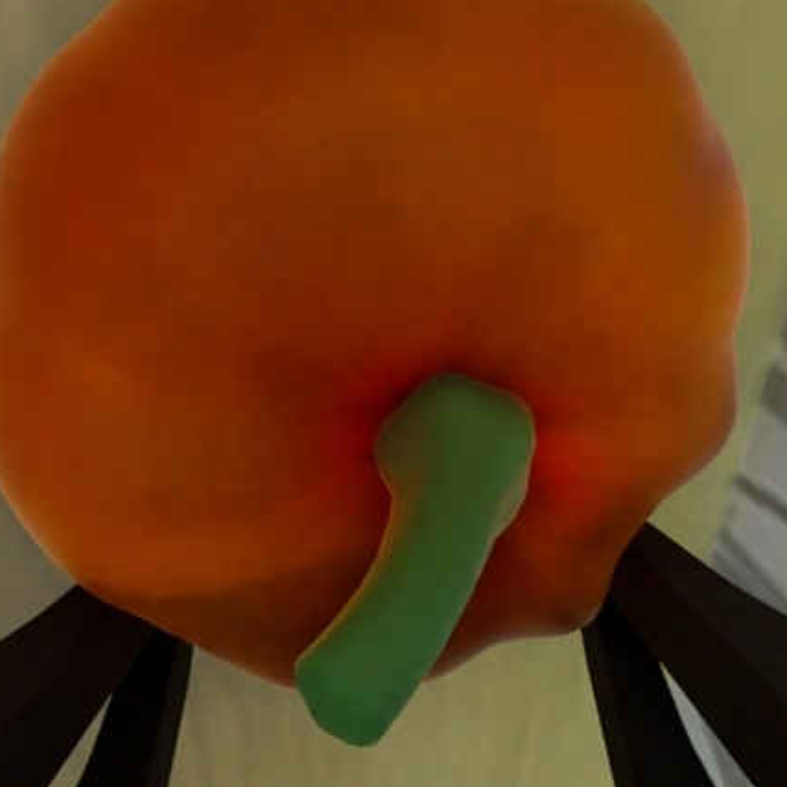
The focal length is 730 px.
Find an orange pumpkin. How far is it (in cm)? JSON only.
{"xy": [404, 316], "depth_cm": 5.6}
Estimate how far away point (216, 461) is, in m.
0.056
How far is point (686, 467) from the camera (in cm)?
6.9
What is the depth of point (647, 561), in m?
0.081
